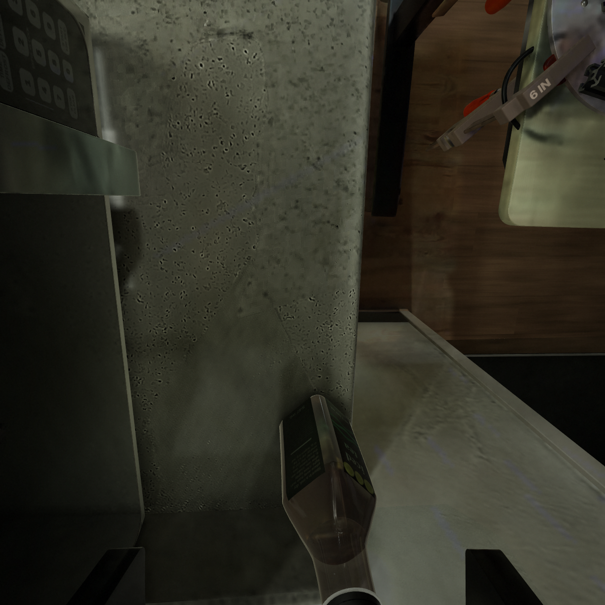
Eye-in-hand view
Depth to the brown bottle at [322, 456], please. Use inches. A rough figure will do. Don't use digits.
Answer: twelve inches
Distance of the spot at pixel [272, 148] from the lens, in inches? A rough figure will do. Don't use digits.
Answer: thirteen inches
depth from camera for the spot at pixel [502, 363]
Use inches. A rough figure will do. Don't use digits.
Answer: fifty-five inches
